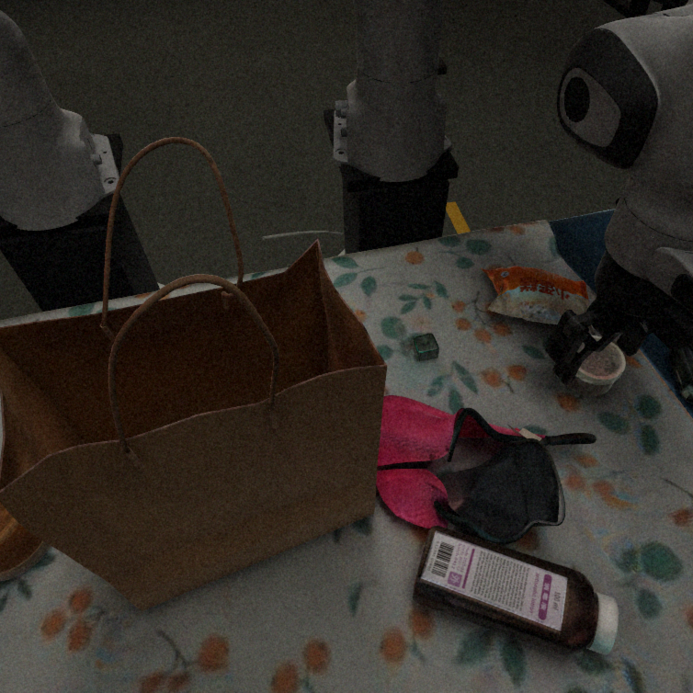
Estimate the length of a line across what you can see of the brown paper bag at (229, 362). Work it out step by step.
Real span ~ 24.9 cm
Opposite edges: (67, 555), (321, 255)
Span in pixels = sqrt((321 - 67)**2 + (555 - 255)**2) = 393 px
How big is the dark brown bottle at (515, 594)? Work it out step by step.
Real span ~ 13.9 cm
Opposite edges: (420, 563), (596, 621)
Span in pixels = sqrt((596 - 420)**2 + (621 - 563)**2) = 185 px
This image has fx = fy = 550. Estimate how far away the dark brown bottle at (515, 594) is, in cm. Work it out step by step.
Depth = focal length * real span / span in pixels = 550 * 13.9 / 185 = 41.3 cm
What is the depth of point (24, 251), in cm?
76.7
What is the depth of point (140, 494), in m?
0.334
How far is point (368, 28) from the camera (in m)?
0.677
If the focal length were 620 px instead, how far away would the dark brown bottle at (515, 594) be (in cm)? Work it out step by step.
Depth = focal length * real span / span in pixels = 620 * 13.9 / 185 = 46.6 cm
